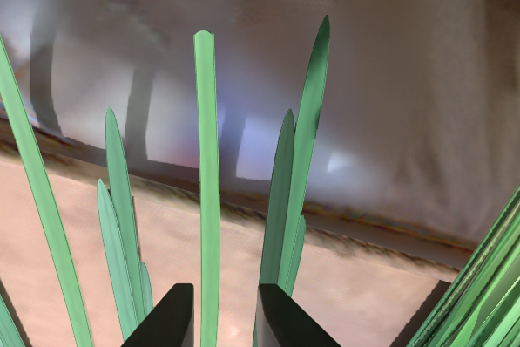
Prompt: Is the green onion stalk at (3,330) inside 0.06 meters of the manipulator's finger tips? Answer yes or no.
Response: no

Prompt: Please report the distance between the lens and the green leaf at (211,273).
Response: 0.213 meters

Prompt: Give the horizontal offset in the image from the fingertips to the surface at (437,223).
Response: 0.071 meters to the right

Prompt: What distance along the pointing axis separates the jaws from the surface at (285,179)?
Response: 0.031 meters

